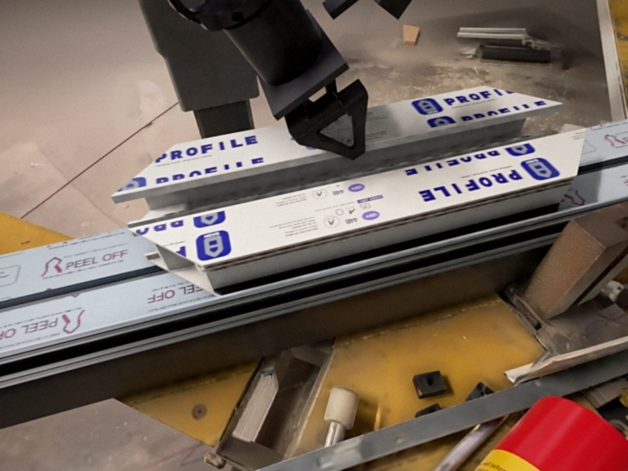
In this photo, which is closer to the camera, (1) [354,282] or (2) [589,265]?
(2) [589,265]

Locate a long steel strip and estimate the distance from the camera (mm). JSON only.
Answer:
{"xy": [490, 410], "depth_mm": 270}

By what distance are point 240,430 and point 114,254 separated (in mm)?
197

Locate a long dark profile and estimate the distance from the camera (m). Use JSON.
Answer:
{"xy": [197, 327], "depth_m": 0.278}

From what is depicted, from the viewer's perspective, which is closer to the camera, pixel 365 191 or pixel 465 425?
pixel 465 425

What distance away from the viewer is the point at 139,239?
377 millimetres

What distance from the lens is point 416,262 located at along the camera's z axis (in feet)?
1.075

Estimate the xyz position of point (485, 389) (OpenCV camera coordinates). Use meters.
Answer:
(0.125, 0.113, 0.286)

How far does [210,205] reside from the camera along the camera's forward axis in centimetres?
36.8

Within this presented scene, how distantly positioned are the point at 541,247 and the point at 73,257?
410 mm

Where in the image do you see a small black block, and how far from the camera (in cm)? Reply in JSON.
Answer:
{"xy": [424, 390], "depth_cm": 29.3}

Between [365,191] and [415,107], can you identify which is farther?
[415,107]

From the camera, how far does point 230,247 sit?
1.013 feet

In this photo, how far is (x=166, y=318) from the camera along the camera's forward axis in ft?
0.934

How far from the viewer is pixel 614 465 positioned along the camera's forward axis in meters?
0.212

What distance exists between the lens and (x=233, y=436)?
0.293m

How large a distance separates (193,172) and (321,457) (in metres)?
0.247

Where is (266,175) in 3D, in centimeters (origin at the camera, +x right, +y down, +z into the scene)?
(-4.7, -5.9, 38.4)

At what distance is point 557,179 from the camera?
0.345 meters

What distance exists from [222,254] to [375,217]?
0.126m
